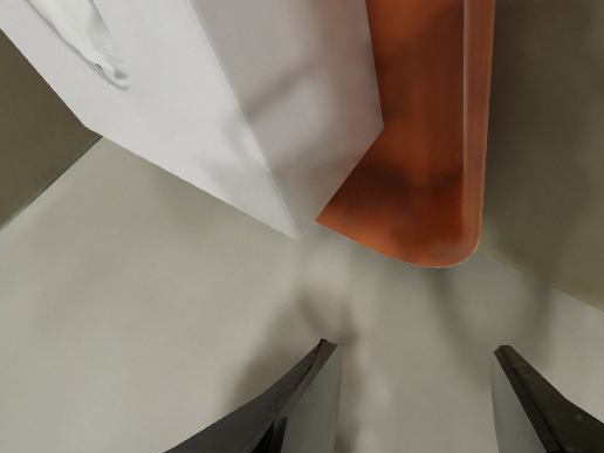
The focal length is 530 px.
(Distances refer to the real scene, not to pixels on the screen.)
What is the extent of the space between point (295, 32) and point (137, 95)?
62 millimetres

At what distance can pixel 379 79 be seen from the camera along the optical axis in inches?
7.71

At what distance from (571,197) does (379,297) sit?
0.111 m

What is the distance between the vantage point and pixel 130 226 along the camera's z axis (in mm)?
323

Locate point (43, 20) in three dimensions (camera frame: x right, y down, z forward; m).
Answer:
(-0.080, -0.066, 0.179)

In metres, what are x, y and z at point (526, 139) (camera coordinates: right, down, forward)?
(0.079, -0.030, 0.176)

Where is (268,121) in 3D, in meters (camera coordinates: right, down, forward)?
(-0.009, -0.030, 0.154)

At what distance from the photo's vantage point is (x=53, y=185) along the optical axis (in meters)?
0.351

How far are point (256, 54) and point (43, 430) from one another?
0.219 metres

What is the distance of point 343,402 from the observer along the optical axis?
0.247m

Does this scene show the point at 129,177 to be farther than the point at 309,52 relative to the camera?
Yes

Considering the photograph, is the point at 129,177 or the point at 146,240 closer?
the point at 146,240

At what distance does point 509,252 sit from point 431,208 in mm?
50

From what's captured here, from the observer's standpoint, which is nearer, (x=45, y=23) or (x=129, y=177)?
(x=45, y=23)

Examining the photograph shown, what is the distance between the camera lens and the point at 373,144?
238mm

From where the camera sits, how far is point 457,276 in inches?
10.32

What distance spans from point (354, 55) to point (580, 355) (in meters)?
0.168

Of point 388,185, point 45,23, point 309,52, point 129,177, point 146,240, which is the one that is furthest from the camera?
point 129,177

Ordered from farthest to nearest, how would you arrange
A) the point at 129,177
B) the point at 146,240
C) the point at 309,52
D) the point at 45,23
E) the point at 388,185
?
the point at 129,177 → the point at 146,240 → the point at 388,185 → the point at 45,23 → the point at 309,52

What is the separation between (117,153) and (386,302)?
0.649ft

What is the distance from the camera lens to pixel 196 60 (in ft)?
0.433

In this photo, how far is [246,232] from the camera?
0.303 meters

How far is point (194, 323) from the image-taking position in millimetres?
283
